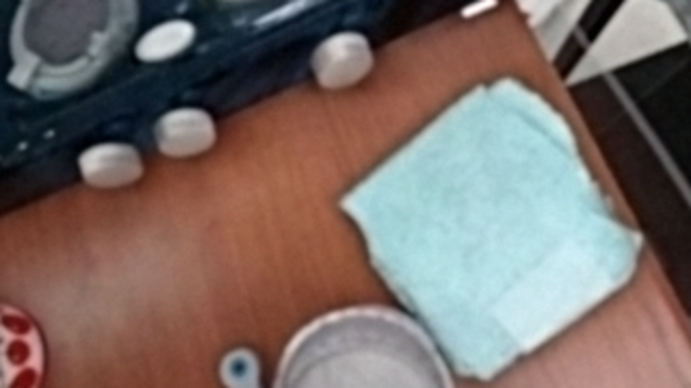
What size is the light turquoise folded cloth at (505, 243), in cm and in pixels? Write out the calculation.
Real size ≈ 10.7 cm
Endpoints: (422, 132), (566, 325)
Size in the image = √((566 − 422)² + (325 − 132)²) = 241 px
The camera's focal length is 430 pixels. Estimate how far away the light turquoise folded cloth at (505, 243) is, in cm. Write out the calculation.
Depth = focal length × real size ÷ size in the image = 430 × 10.7 ÷ 241 = 19.1 cm
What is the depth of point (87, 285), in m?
0.244
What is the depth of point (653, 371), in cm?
18.3
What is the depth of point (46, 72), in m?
0.215
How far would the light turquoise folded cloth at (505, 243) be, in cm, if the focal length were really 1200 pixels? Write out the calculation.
Depth = focal length × real size ÷ size in the image = 1200 × 10.7 ÷ 241 = 53.3 cm
